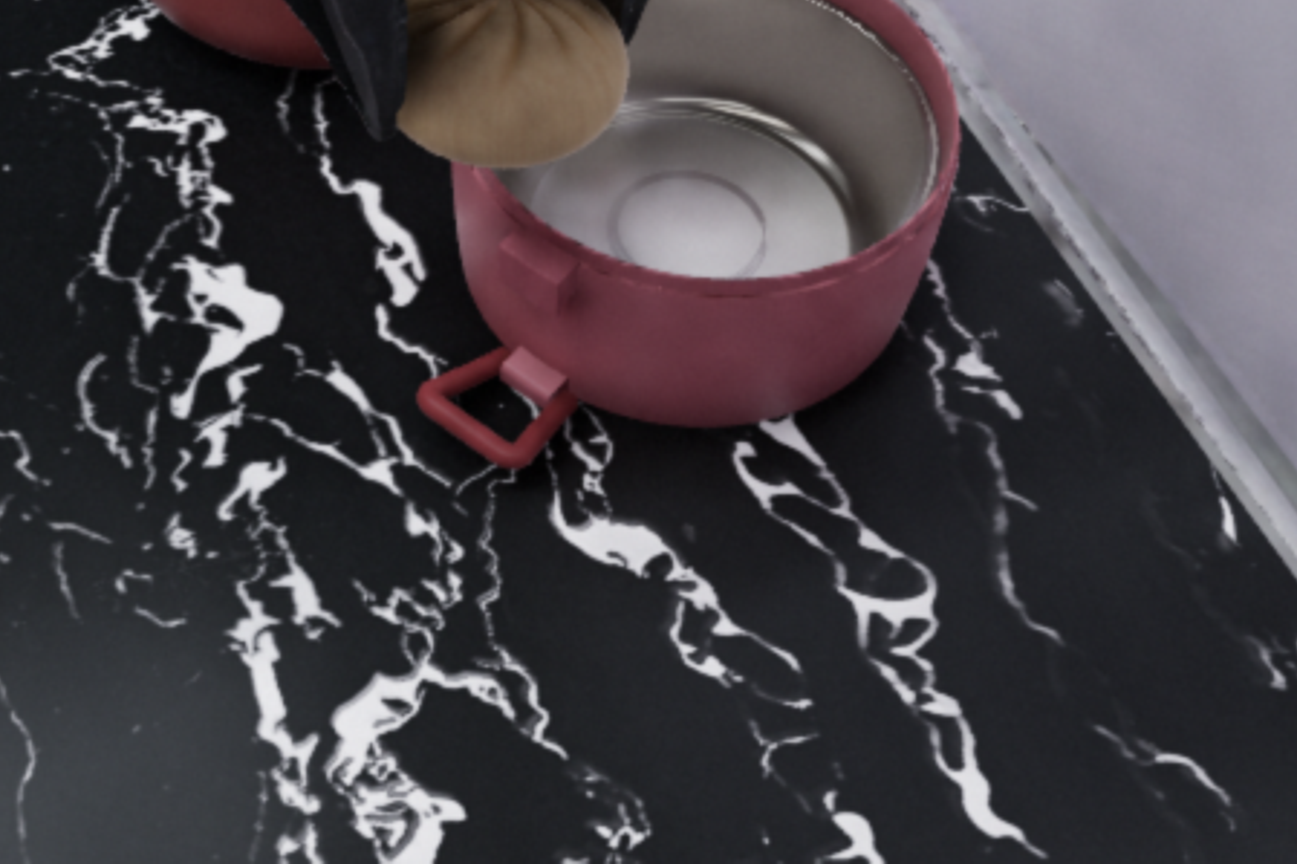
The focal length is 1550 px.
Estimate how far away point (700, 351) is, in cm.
41.7
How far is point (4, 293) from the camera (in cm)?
46.1
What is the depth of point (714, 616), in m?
0.41
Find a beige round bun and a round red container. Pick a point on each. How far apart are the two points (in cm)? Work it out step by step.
Beige round bun: pixel (541, 88), depth ≈ 34.4 cm
Round red container: pixel (743, 105), depth ≈ 52.0 cm
Difference in the image plane ≈ 6.2 cm
Depth difference = 52.0 - 34.4 = 17.6 cm
Straight-line distance = √(difference in the image plane² + depth difference²) = √(6.2² + 17.6²) = 18.7 cm
